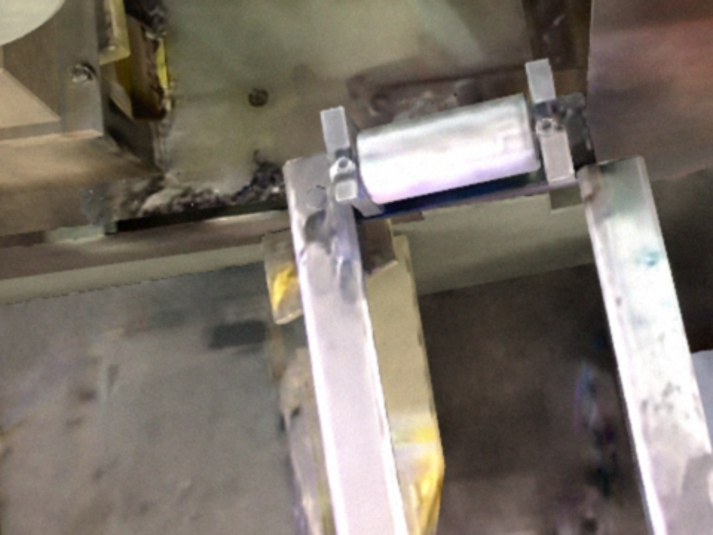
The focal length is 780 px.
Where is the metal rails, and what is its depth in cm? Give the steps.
Pixel: (684, 510)
Endpoints: (616, 360), (687, 343)
Size in pixels = sqrt((687 - 616)^2 + (360 - 343)^2) = 73 px
True size ≈ 4.7 cm
Distance = focal length * true size / size in pixels = 780 * 4.7 / 73 = 50.2 cm
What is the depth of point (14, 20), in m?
0.479
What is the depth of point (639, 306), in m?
0.521
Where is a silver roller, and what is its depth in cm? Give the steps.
Pixel: (406, 155)
Endpoints: (439, 112), (455, 186)
Size in pixels = sqrt((455 - 439)^2 + (186 - 112)^2) = 76 px
True size ≈ 4.9 cm
Distance = focal length * true size / size in pixels = 780 * 4.9 / 76 = 50.3 cm
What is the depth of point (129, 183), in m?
0.759
